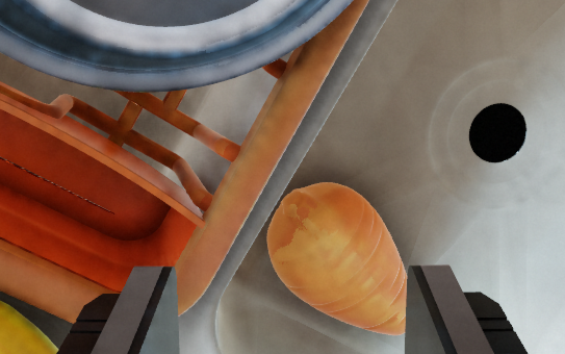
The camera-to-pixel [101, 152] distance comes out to 182 millimeters.
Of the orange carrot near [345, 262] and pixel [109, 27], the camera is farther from the orange carrot near [345, 262].
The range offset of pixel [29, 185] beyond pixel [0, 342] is 36 millimeters.
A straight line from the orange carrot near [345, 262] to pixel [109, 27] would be 93 millimeters long.
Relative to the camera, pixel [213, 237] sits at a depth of 189 millimeters.
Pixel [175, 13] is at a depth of 186 millimeters.
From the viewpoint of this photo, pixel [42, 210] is 210 millimeters away.
